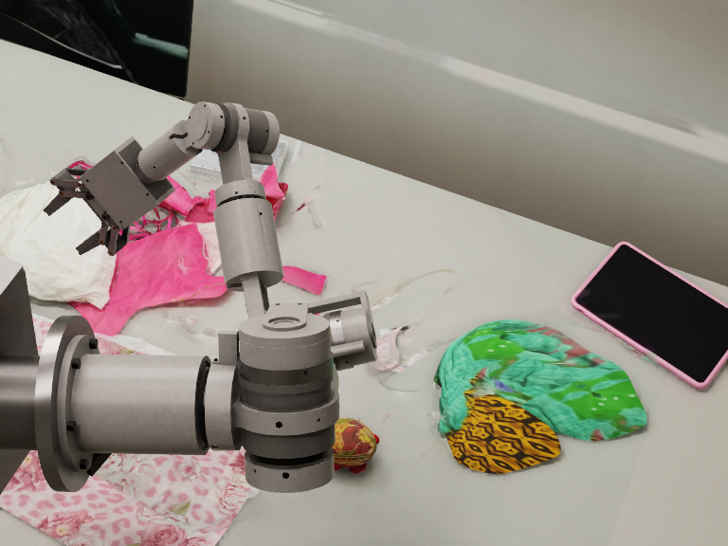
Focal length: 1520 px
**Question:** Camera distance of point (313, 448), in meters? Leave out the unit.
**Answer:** 1.40

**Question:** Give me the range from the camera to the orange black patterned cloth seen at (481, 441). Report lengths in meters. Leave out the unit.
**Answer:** 2.17

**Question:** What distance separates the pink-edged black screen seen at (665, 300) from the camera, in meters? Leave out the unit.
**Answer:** 2.37

